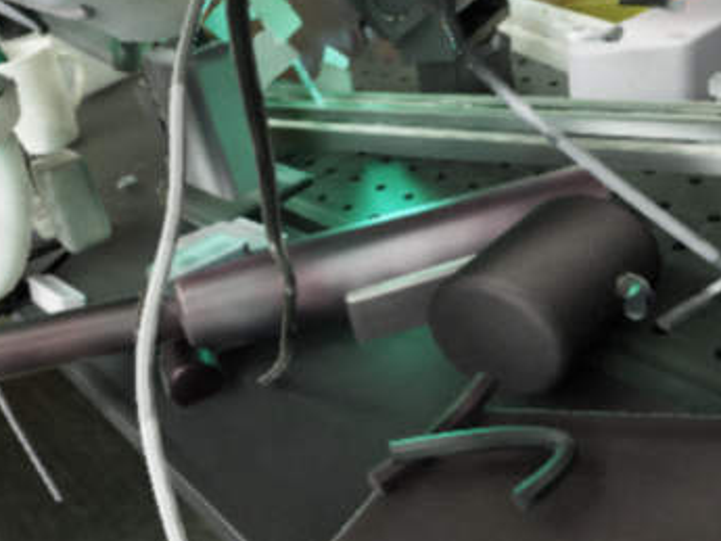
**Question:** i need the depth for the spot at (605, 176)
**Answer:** 217 mm

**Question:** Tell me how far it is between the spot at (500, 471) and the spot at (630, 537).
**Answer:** 36 mm

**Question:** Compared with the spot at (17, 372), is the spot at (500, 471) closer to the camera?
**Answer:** Yes

